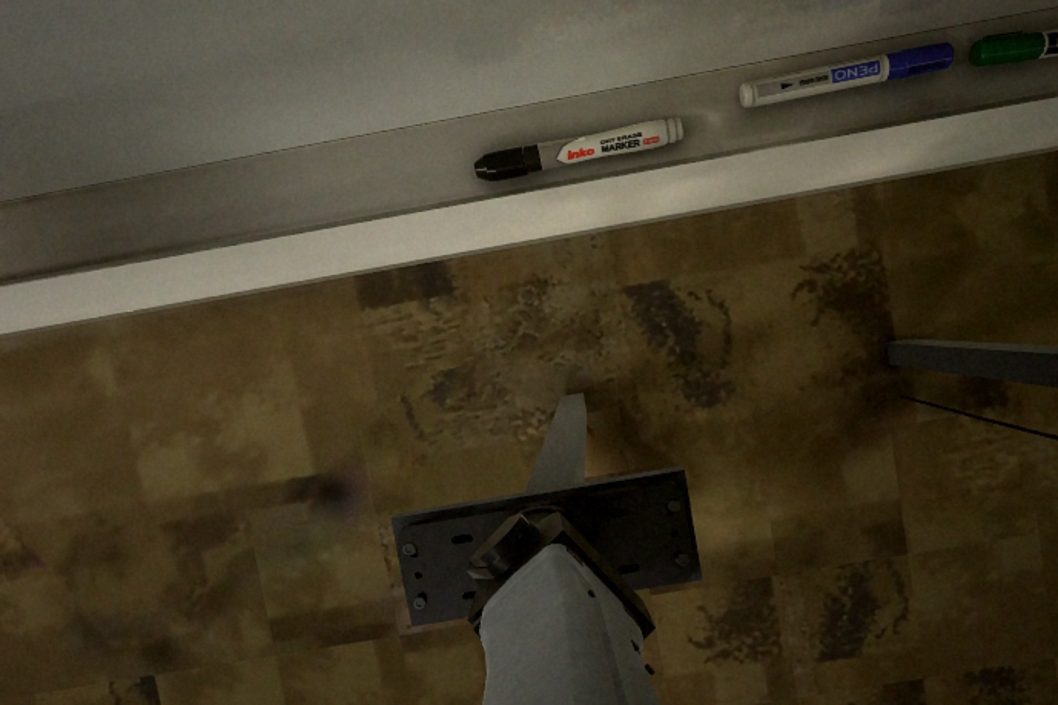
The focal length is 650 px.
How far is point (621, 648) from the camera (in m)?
0.233
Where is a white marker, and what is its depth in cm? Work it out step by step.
Location: (653, 132)
Edges: (525, 159), (681, 128)
Apparent span = √((681 - 525)² + (159 - 128)²) = 159 px
Actual span ≈ 10.3 cm
Distance from the camera = focal length · actual span / apparent span = 650 · 10.3 / 159 = 42.1 cm
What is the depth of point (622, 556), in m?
0.450
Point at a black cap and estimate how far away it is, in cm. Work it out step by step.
Location: (513, 157)
Edges: (474, 170), (524, 160)
Apparent span = √((524 - 474)² + (170 - 160)²) = 51 px
Actual span ≈ 3.4 cm
Distance from the camera = focal length · actual span / apparent span = 650 · 3.4 / 51 = 43.3 cm
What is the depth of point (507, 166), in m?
0.424
